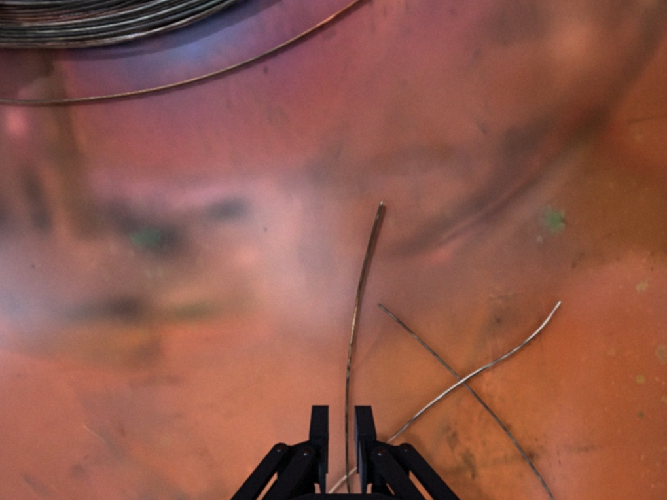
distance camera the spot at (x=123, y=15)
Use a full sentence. The depth at the spot at (x=123, y=15) is 6.9 in.
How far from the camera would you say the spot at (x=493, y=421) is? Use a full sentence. The spot at (x=493, y=421) has a depth from the camera of 8.5 in.
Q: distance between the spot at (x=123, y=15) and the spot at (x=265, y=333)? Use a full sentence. As the crow flies, the spot at (x=123, y=15) to the spot at (x=265, y=333) is 7.7 in.
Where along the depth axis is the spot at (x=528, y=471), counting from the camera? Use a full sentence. Seen from the camera, the spot at (x=528, y=471) lies at a depth of 8.7 in.
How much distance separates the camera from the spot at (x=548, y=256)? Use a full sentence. Relative to the camera, the spot at (x=548, y=256) sits at a depth of 7.9 in.
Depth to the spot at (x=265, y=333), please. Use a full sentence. In this image, the depth of the spot at (x=265, y=333) is roughly 8.2 in.
